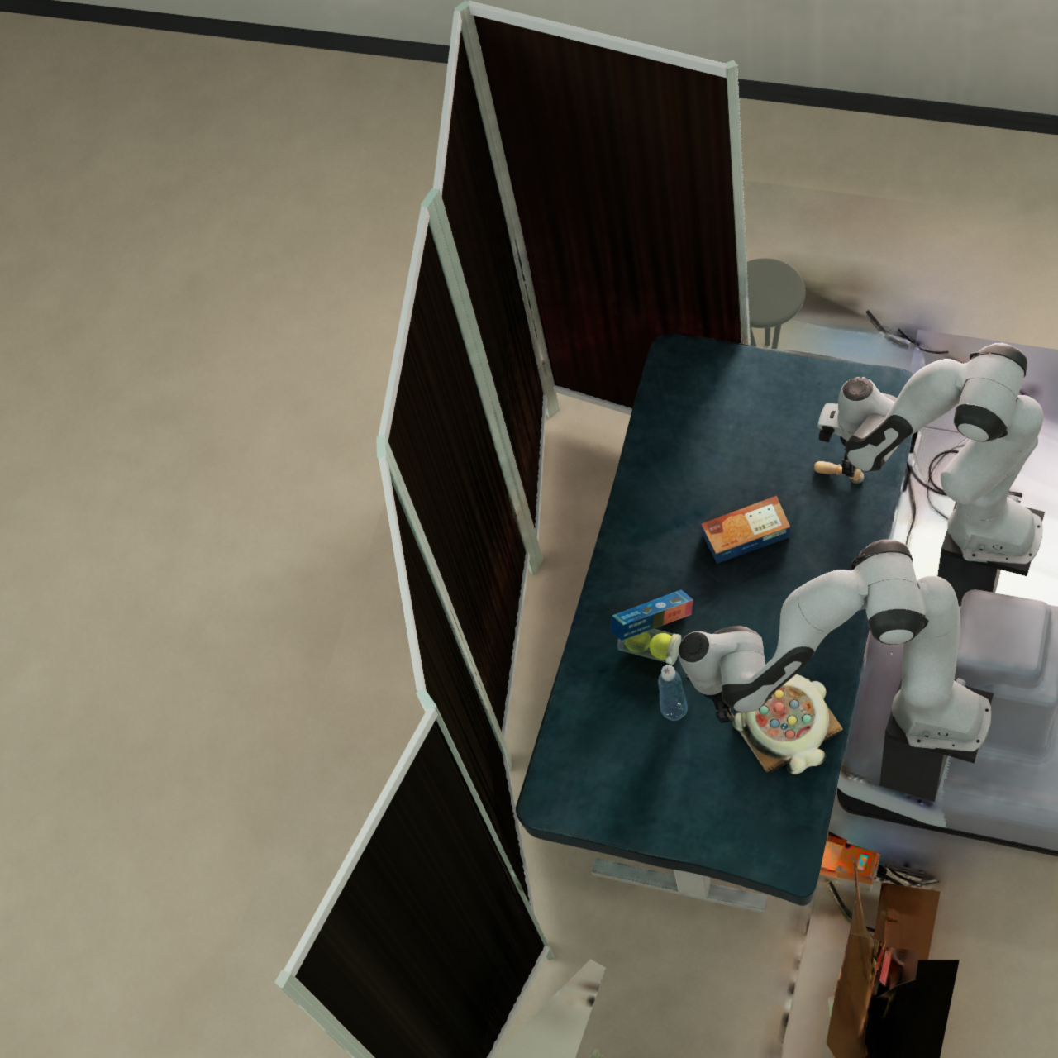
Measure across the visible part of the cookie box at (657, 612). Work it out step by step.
Actual size ≈ 22.4 cm
Edge pixels: (610, 630), (693, 599)
Size in the image = √((693 - 610)² + (630 - 599)²) = 89 px
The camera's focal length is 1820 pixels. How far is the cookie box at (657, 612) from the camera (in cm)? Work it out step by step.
Distance from the camera = focal length × actual size / size in the image = 1820 × 22.4 / 89 = 458.1 cm
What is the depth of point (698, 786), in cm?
423.1
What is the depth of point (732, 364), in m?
4.76
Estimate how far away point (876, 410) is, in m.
4.17
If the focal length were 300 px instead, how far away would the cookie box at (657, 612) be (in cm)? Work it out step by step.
Distance from the camera = focal length × actual size / size in the image = 300 × 22.4 / 89 = 75.5 cm
